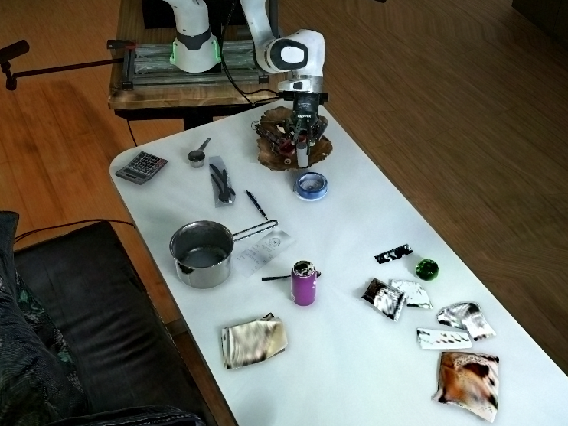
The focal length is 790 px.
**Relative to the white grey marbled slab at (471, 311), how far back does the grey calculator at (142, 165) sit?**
1.4 ft

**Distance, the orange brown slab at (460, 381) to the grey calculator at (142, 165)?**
3.9 ft

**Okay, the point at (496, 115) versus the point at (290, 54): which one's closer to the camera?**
The point at (290, 54)

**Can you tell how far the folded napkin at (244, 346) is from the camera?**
6.6 ft

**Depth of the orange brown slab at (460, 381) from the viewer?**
6.3 ft

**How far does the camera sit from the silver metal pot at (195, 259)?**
7.3 ft

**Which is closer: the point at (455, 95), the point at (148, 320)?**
The point at (148, 320)

